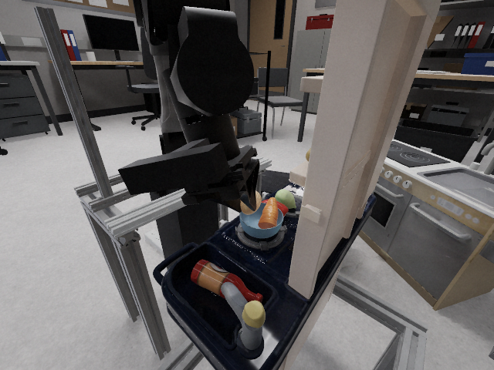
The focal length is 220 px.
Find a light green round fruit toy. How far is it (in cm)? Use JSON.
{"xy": [285, 195], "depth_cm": 41.2}
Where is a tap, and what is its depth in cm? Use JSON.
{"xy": [253, 330], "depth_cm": 20.4}
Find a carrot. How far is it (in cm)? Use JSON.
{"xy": [269, 211], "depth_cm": 35.5}
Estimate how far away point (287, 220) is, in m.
0.406
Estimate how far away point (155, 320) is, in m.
0.585
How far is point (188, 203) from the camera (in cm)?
24.7
